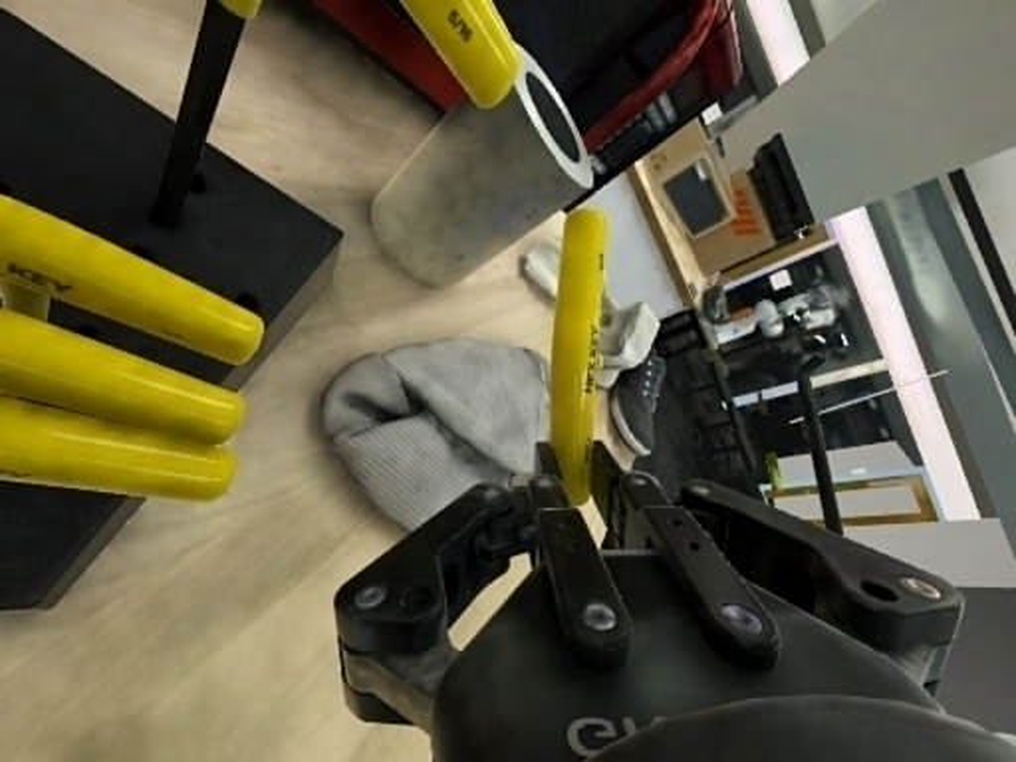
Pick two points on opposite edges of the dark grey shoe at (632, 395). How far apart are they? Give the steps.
Real size ≈ 7.2 cm
Endpoints: (605, 391), (654, 399)
Size in pixels = √((654 − 605)² + (399 − 391)²) = 50 px
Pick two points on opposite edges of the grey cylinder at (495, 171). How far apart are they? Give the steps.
Real size ≈ 17.5 cm
Endpoints: (399, 268), (563, 104)
Size in pixels = √((563 − 399)² + (268 − 104)²) = 232 px
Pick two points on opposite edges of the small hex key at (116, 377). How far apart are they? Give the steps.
Real size ≈ 1.4 cm
Endpoints: (103, 418), (125, 351)
Size in pixels = √((125 − 103)² + (418 − 351)²) = 71 px
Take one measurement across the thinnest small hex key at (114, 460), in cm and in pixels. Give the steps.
Real size ≈ 1.4 cm
Endpoints: (110, 491), (120, 423)
Size in pixels = √((120 − 110)² + (491 − 423)²) = 69 px
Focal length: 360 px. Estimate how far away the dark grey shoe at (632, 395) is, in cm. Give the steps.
Distance = focal length × real size ÷ size in pixels = 360 × 7.2 ÷ 50 = 51.8 cm
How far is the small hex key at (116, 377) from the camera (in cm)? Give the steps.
Distance = focal length × real size ÷ size in pixels = 360 × 1.4 ÷ 71 = 7.1 cm
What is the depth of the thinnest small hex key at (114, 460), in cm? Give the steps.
Distance = focal length × real size ÷ size in pixels = 360 × 1.4 ÷ 69 = 7.3 cm
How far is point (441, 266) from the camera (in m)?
0.294
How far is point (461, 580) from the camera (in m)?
0.098
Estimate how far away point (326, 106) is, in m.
0.298
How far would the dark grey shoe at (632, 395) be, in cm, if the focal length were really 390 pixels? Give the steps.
Distance = focal length × real size ÷ size in pixels = 390 × 7.2 ÷ 50 = 56.2 cm
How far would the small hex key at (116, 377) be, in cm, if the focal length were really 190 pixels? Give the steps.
Distance = focal length × real size ÷ size in pixels = 190 × 1.4 ÷ 71 = 3.7 cm
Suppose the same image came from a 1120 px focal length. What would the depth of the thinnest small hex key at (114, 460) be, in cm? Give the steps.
Distance = focal length × real size ÷ size in pixels = 1120 × 1.4 ÷ 69 = 22.7 cm
